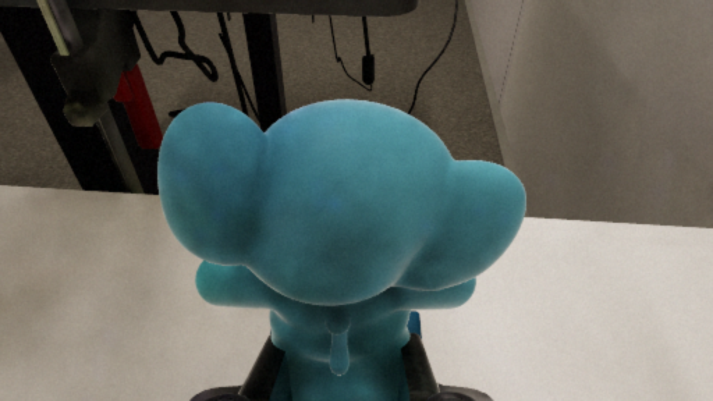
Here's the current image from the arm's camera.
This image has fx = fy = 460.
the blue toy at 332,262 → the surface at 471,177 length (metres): 0.03
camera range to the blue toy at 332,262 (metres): 0.09
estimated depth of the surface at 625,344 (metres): 0.22
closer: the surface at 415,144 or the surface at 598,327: surface at 415,144
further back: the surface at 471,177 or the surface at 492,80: surface at 492,80
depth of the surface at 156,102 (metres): 1.60
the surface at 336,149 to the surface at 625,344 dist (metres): 0.21
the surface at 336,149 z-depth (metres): 0.08
